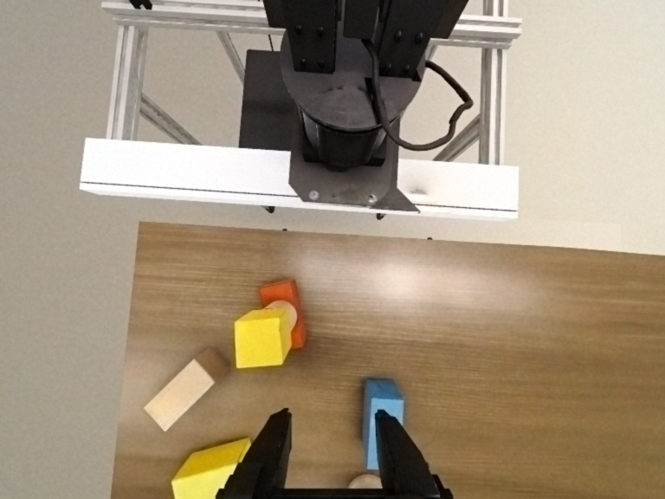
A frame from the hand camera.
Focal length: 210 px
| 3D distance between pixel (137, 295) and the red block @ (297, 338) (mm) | 179 |
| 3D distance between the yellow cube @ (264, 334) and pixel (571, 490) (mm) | 352 |
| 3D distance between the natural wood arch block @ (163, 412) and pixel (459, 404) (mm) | 284 |
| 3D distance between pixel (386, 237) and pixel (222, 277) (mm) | 179 |
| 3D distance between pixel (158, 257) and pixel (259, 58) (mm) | 529 |
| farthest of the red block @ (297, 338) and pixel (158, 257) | pixel (158, 257) |
